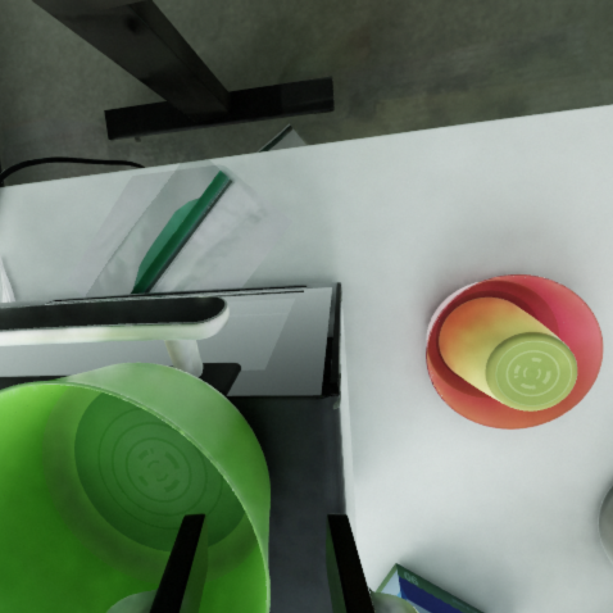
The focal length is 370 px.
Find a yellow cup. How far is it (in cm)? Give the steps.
Location: (521, 366)
Endpoints: (449, 314), (566, 395)
Span in pixels = √((566 - 449)² + (395 - 314)²) = 142 px
Real span ≈ 10.0 cm
Distance = focal length · real span / span in pixels = 370 · 10.0 / 142 = 26.1 cm
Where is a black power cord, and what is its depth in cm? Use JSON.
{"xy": [21, 164], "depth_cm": 39.1}
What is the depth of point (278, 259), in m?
0.344
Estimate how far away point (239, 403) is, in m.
0.150
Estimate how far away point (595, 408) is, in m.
0.316
